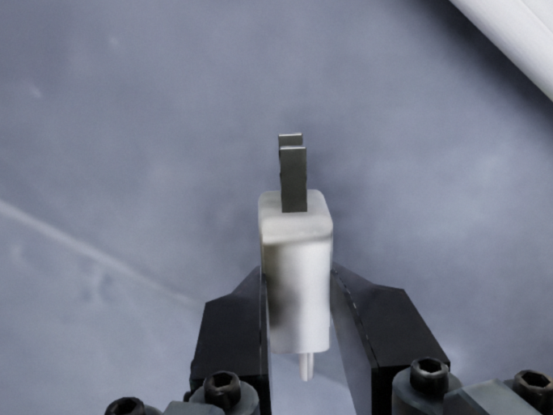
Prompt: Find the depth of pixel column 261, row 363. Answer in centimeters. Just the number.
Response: 7.9

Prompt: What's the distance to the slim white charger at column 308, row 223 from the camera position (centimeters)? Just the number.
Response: 11.6

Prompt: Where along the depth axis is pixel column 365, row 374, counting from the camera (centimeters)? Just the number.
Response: 8.2

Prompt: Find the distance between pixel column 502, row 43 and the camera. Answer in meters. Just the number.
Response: 0.153

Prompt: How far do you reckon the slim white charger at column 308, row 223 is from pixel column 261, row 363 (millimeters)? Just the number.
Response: 44

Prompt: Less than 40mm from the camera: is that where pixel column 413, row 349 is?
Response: No

